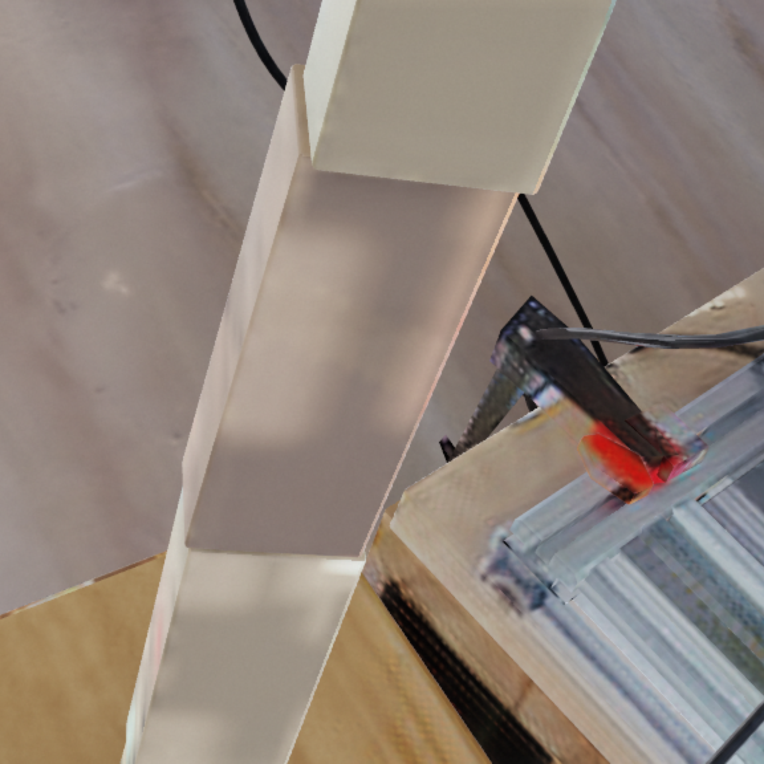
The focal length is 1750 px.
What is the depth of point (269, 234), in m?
0.196
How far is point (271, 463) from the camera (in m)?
0.225
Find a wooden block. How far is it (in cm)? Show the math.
Position in the image: (338, 435)
Edges: (226, 301), (445, 361)
Size in pixels = sqrt((445 - 226)^2 + (361 - 301)^2) = 227 px
Actual size: about 2.8 cm
Distance = focal length * actual size / size in pixels = 1750 * 2.8 / 227 = 21.6 cm
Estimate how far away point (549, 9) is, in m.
0.168
